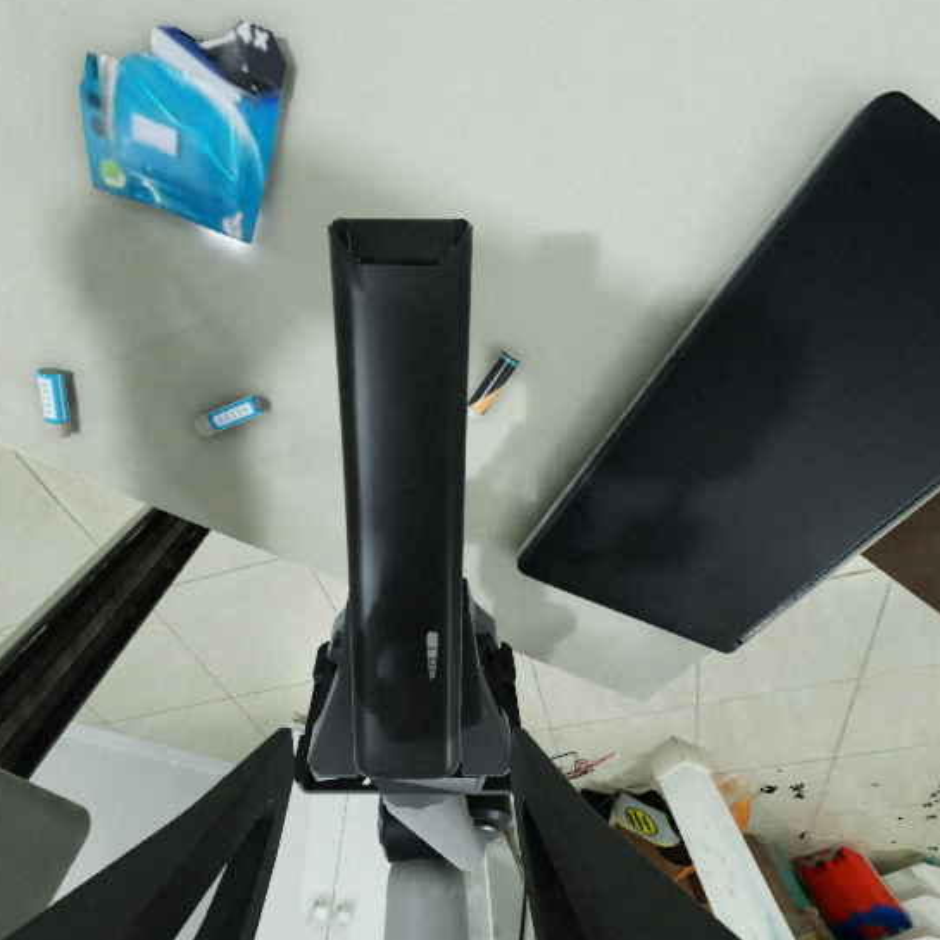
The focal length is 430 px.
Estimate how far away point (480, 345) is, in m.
0.293
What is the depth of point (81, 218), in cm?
25.6
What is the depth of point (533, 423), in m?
0.321
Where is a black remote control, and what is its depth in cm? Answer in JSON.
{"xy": [373, 240], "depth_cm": 10.0}
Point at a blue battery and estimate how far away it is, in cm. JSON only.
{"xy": [230, 413], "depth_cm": 30.3}
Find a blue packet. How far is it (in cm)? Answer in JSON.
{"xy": [190, 114], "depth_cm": 22.1}
